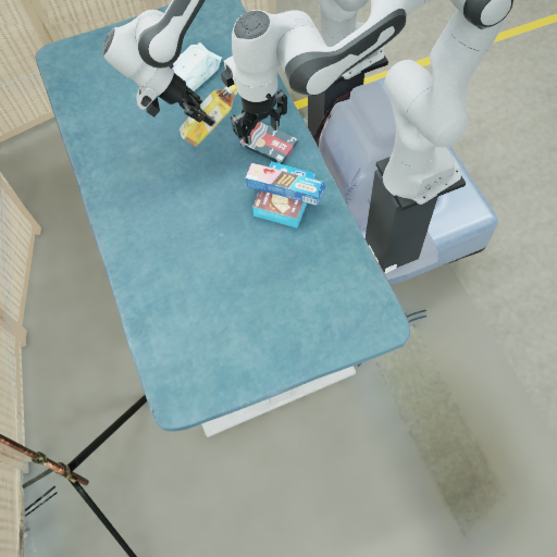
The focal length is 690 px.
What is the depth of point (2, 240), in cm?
253.3
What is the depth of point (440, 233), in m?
2.42
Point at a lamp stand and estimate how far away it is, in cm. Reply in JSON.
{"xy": [96, 443], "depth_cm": 219.4}
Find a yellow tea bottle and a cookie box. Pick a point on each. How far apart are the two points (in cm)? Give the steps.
Yellow tea bottle: pixel (220, 100), depth ≈ 183.2 cm
Cookie box: pixel (274, 207), depth ≈ 191.6 cm
Gap in the image plane ≈ 31.2 cm
Depth gap = 191.6 - 183.2 = 8.4 cm
Total distance = √(gap in the image plane² + depth gap²) = √(31.2² + 8.4²) = 32.3 cm
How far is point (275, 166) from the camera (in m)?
1.97
